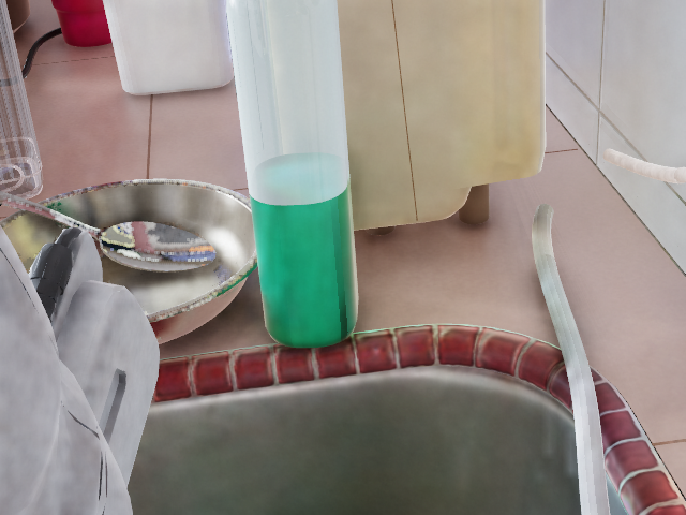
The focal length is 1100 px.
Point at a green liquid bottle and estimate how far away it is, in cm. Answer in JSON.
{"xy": [291, 79], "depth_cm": 46.6}
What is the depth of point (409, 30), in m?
0.53
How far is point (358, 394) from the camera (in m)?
0.54
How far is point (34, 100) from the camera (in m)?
0.87
